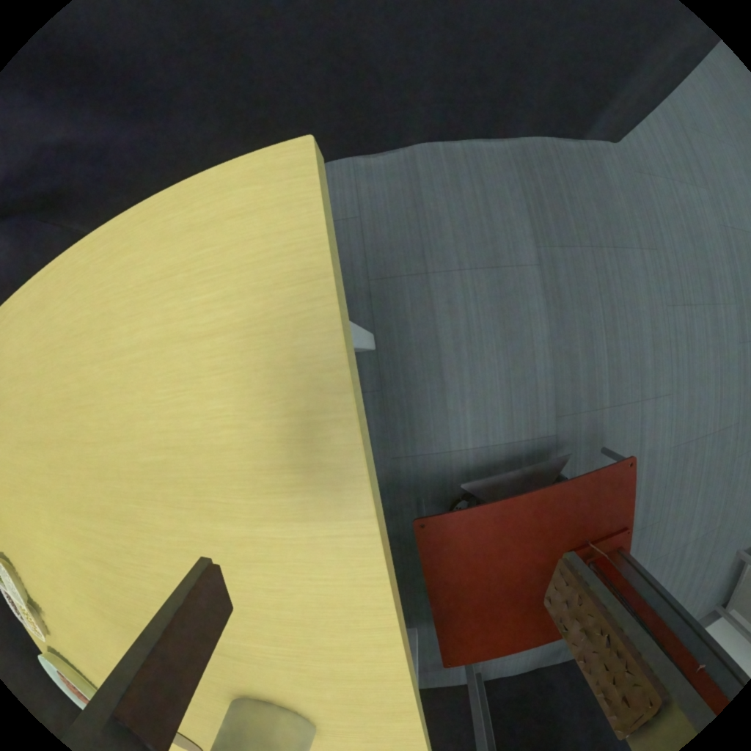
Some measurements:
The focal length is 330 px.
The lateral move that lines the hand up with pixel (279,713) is 0.086 m left.
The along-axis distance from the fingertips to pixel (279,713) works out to 0.060 m.
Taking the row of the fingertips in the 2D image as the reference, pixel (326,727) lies below it.
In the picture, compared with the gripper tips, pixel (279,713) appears lower.
